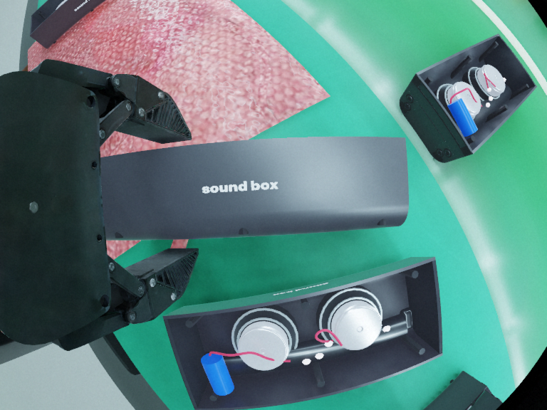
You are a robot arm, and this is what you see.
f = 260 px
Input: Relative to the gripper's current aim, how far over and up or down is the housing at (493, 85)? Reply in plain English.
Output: Pointing the fingers straight at the housing at (493, 85) calls for a shift of 0.336 metres to the right and 0.145 metres up.
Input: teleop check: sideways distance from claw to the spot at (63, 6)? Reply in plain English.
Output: With respect to the gripper tips, the lateral displacement of the spot at (63, 6) is 0.283 metres to the left.
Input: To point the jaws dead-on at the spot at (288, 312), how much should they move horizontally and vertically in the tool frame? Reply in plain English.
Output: The planar move that aligns the end effector with the spot at (288, 312) is 0.079 metres to the right and 0.105 metres down.
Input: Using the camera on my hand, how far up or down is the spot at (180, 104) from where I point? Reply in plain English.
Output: In the wrist camera image, the vertical offset of the spot at (180, 104) from the gripper's pointing line is 0.103 metres up.
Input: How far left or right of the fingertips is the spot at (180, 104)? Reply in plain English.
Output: For the fingers to line up with the spot at (180, 104), the hand should shift 0.040 metres to the left.
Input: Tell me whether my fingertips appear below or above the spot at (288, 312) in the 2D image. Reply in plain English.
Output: In the 2D image, the fingertips are above the spot at (288, 312).
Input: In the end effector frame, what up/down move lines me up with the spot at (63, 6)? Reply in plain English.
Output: To bring the jaws onto the spot at (63, 6) vertically in the wrist view, the gripper should travel 0.323 metres up.
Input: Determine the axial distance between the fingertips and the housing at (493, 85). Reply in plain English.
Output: For the fingertips to be even with the housing at (493, 85), the arm must advance 0.068 metres.
